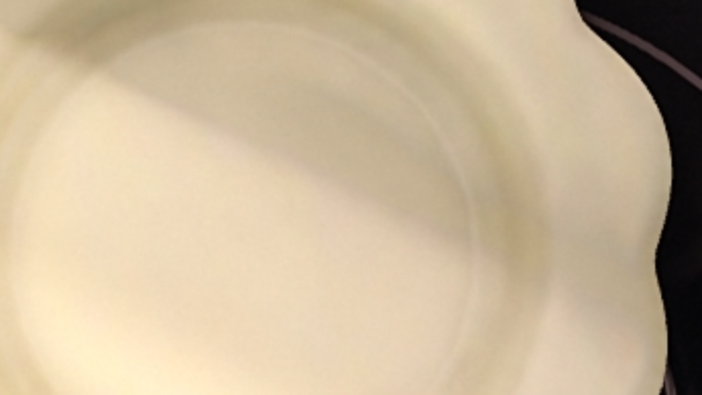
How much distance lies between the spot at (x=580, y=104) and the spot at (x=204, y=13), point to point, in meters? Answer in JSON.
Answer: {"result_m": 0.044}
I'd like the distance from the camera to the spot at (x=601, y=320). [meters] Answer in JSON.
Answer: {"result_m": 0.429}
Guess how far the spot at (x=580, y=104) is from the lens. [meters] Answer in JSON.
Answer: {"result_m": 0.433}
Give me the depth of the spot at (x=204, y=13). [meters] Answer in JSON.
Answer: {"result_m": 0.439}
How far away from the viewer does the spot at (x=131, y=41) sit, in meters? Answer in JSON.
Answer: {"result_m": 0.439}
Where along the depth axis is the spot at (x=471, y=300), counting from the camera, in meters? Answer in JSON.
Answer: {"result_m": 0.436}
Distance, the spot at (x=471, y=300) to the spot at (x=601, y=320), in meters? Answer in JSON.
Answer: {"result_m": 0.016}
